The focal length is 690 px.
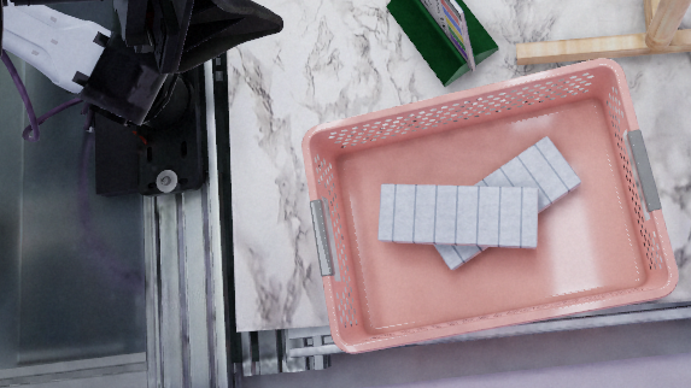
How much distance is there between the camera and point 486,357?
2.371ft

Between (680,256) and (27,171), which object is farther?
(27,171)

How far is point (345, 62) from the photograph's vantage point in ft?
2.448

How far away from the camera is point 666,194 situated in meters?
0.642

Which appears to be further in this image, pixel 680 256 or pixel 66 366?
pixel 66 366

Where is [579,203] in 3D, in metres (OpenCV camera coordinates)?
(0.226, 0.009, 0.659)

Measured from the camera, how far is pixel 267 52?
0.772m

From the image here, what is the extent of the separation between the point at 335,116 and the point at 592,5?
287 mm

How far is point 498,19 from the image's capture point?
2.330ft

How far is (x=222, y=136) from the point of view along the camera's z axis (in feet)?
2.551

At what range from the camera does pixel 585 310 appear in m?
0.565

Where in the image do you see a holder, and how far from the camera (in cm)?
[437, 47], 70.0 cm

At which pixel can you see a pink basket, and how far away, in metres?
(605, 231), 0.649 metres

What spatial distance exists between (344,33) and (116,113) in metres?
0.256

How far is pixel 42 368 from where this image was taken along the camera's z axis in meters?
0.782

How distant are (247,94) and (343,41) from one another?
0.394ft

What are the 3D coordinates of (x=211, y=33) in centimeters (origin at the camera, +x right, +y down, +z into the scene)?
(-8.0, -9.7, 41.9)

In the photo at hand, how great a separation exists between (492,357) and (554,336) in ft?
0.219

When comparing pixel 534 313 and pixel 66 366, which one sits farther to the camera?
pixel 66 366
